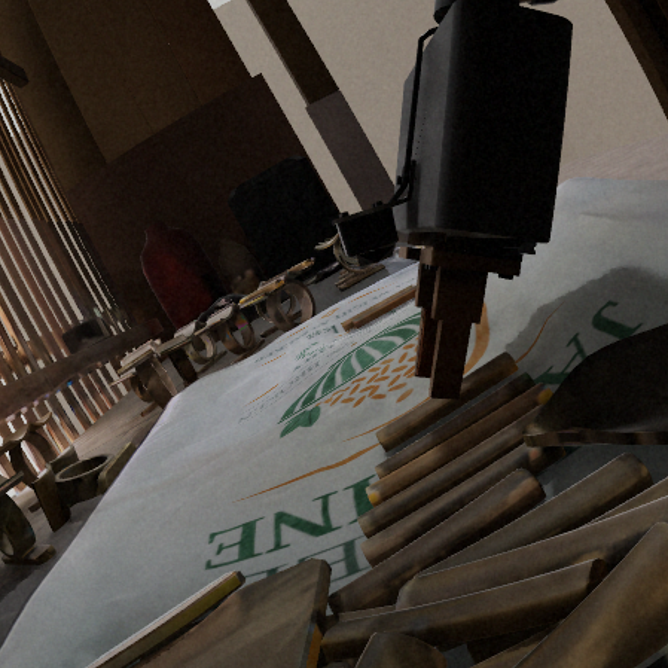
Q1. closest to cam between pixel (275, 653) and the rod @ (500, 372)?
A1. pixel (275, 653)

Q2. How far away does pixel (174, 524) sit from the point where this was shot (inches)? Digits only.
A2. 12.0

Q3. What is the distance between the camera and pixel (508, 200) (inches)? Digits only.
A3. 7.7

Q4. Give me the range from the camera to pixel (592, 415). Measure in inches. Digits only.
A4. 7.1

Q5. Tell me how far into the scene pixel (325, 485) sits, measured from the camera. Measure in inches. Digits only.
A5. 10.8

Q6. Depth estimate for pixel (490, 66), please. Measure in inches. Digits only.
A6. 7.4

